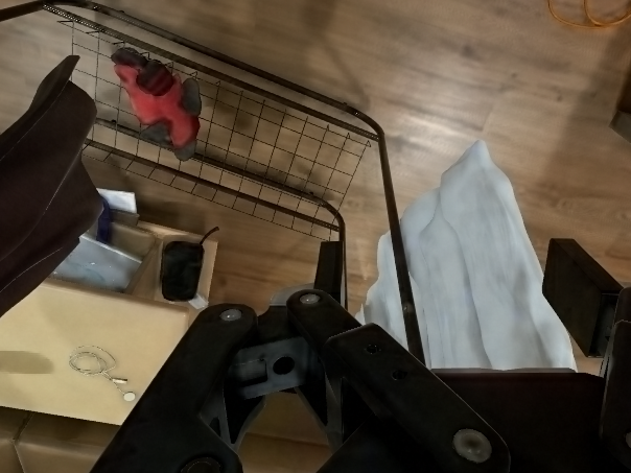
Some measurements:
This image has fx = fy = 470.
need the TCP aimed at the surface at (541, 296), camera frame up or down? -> down
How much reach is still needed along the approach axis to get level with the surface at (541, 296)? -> ~236 millimetres
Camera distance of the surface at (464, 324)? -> ~541 millimetres
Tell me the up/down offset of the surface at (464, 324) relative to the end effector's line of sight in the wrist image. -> 230 millimetres down
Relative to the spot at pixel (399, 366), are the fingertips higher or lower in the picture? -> higher
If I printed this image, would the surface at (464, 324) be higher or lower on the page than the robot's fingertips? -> lower
